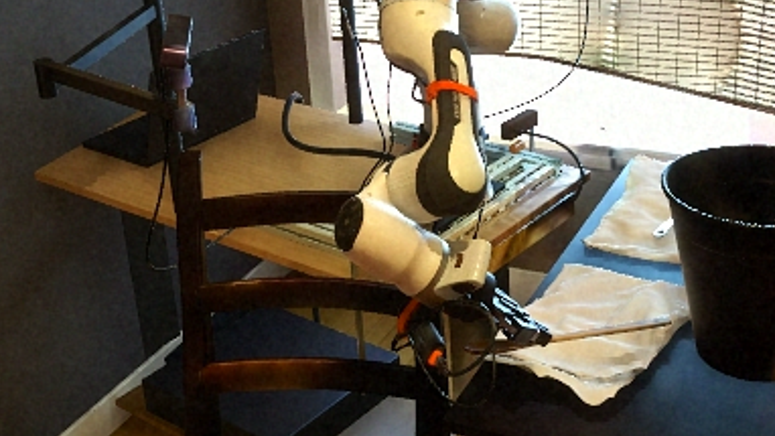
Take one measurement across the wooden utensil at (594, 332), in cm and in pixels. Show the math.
Real size ≈ 17.7 cm
Endpoints: (551, 339), (671, 320)
Apparent size = √((671 − 551)² + (339 − 320)²) = 121 px
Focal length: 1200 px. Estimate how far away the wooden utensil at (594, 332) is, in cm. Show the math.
Distance = focal length × real size ÷ apparent size = 1200 × 17.7 ÷ 121 = 175.5 cm
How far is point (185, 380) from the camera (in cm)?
191.7
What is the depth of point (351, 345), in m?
2.914
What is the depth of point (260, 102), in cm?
293.4
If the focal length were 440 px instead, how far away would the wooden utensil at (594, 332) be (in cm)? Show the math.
Distance = focal length × real size ÷ apparent size = 440 × 17.7 ÷ 121 = 64.4 cm
